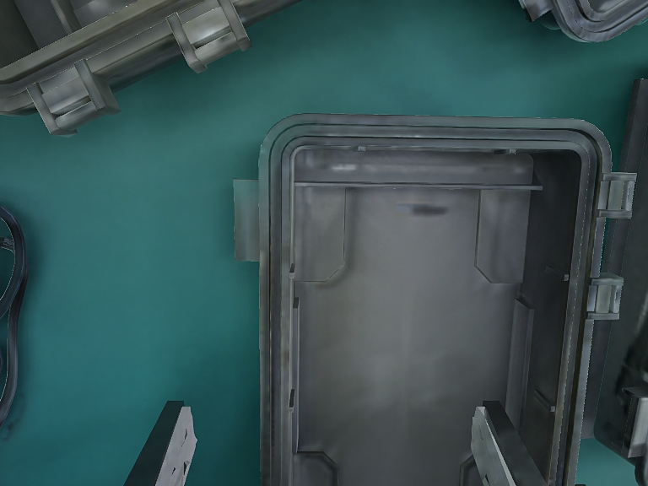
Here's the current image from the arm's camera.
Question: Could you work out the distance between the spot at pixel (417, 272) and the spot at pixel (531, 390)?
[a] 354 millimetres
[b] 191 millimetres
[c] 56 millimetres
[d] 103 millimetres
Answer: c

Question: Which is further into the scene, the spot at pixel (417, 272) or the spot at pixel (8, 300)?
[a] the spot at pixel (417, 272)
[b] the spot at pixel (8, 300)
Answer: a

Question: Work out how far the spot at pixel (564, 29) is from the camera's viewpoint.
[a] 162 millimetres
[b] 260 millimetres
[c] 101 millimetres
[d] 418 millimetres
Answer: a

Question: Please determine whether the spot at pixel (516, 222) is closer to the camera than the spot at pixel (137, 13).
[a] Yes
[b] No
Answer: b

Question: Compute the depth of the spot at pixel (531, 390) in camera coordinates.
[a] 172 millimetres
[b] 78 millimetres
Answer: a

